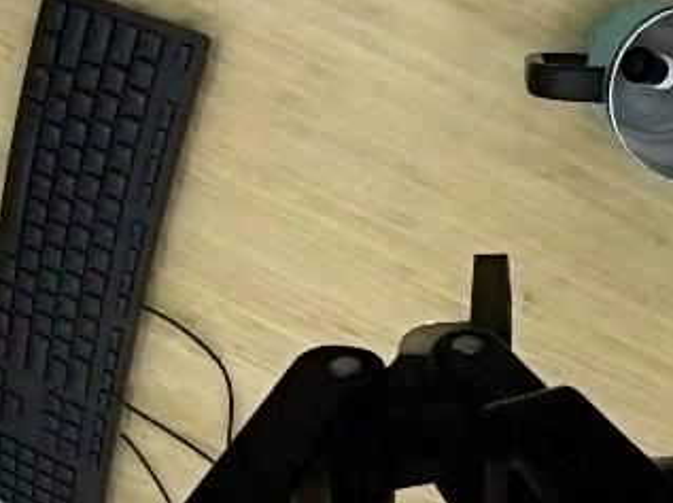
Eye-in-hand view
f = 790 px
Operator: closer one? the black keyboard at (62,192) / pixel (296,482)
Robot: pixel (296,482)
Operator: distance camera the teal mug at (642,117)
(Unit: centimeters) A rough figure will do.
Robot: approximately 45 centimeters
Operator: How far from the camera would you say pixel (383,183) is in centimeters? A rough figure will do.
Robot: approximately 51 centimeters
Operator: Find the depth of pixel (43,102). (Unit: centimeters) A rough figure will do.
Robot: approximately 51 centimeters
Operator: Pixel (451,410) — depth in centimeters? A rough figure will do.
Robot: approximately 12 centimeters
Operator: How far into the scene is pixel (372,149), counting from the camera in centimeters? A rough figure will do.
Robot: approximately 50 centimeters
